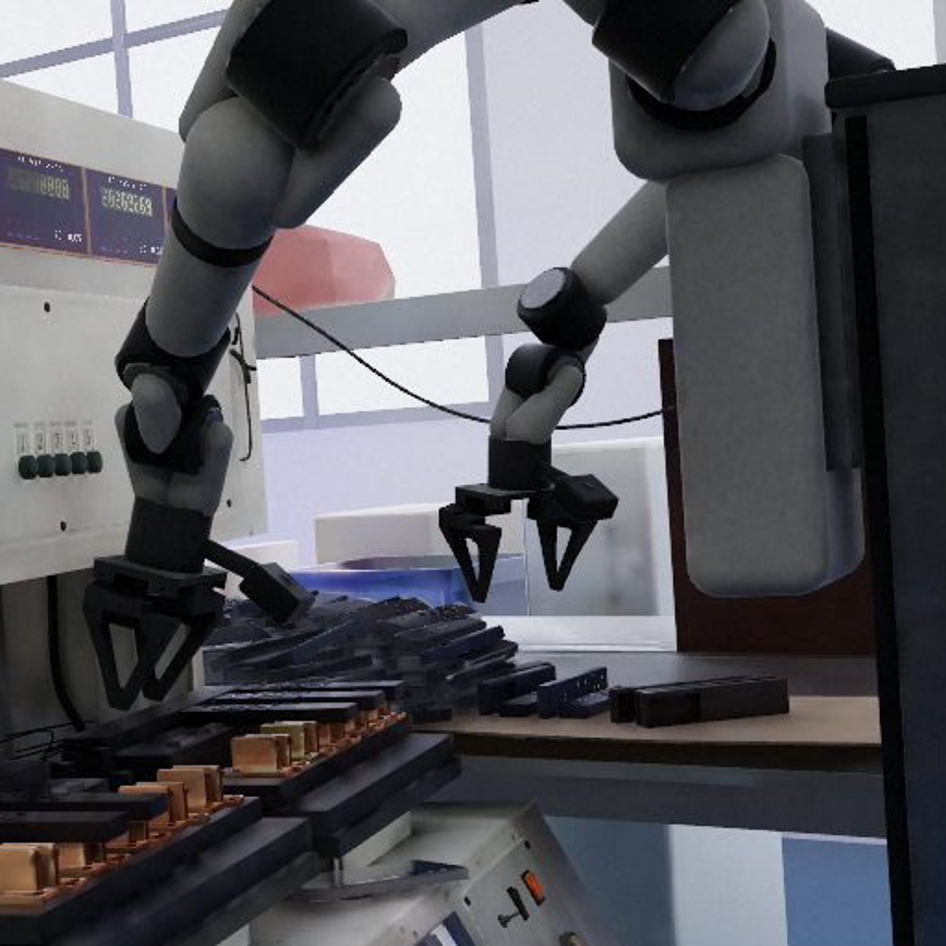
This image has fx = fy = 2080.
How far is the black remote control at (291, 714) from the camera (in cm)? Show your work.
Actual span ≈ 15.5 cm
Edges: (179, 716), (357, 713)
Apparent span = √((357 − 179)² + (716 − 713)²) = 178 px
Distance = focal length × actual span / apparent span = 2080 × 15.5 / 178 = 181.1 cm
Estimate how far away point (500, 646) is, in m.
2.25
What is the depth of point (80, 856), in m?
1.30
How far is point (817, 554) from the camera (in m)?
1.35
